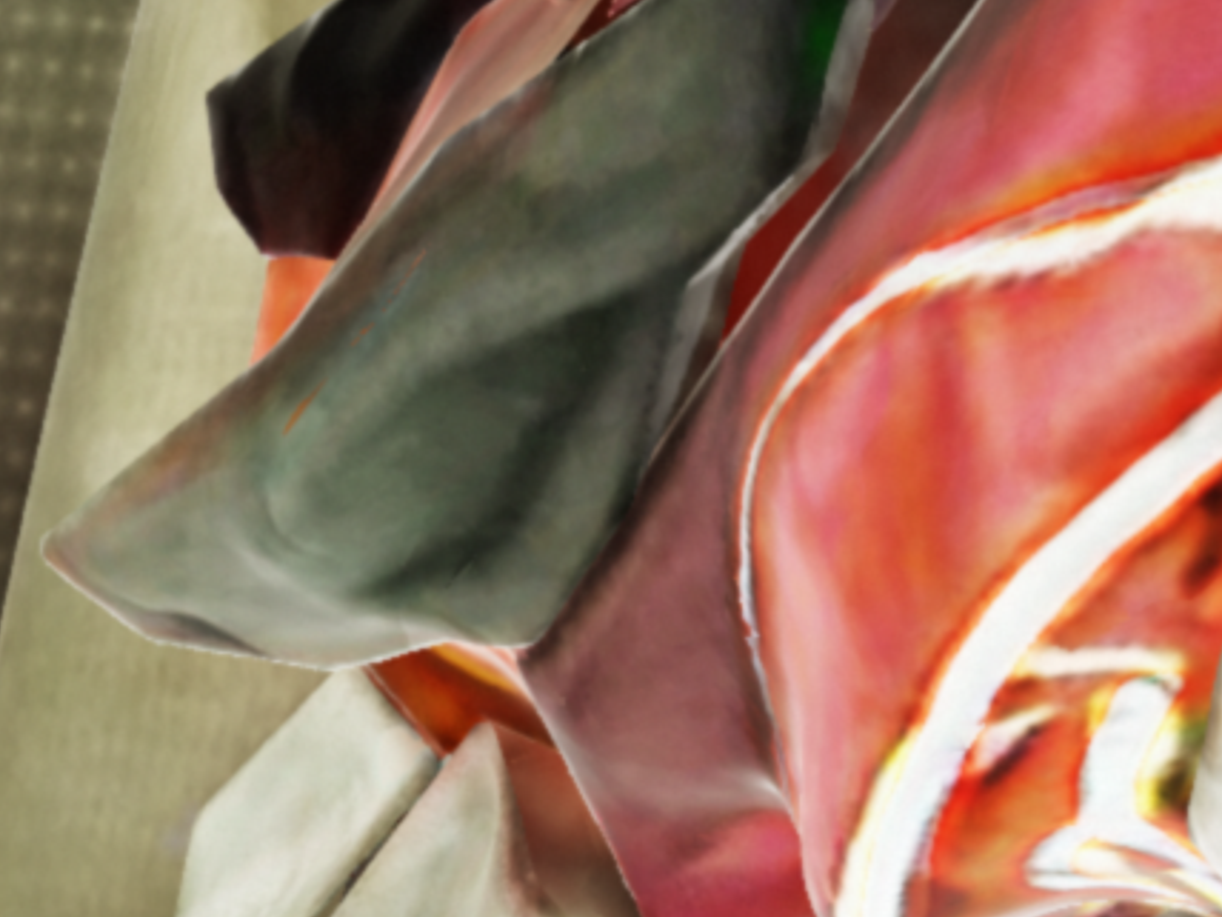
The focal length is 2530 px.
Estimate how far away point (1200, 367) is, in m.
0.385
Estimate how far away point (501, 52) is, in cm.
58.9
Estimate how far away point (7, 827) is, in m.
0.691
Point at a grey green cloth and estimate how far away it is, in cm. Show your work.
Pixel: (569, 352)
Edge pixels: (399, 197), (651, 453)
Size in pixels = sqrt((651 - 399)**2 + (453 - 197)**2) = 359 px
Physical size ~ 7.1 cm
Depth = focal length * physical size / size in pixels = 2530 * 7.1 / 359 = 50.0 cm
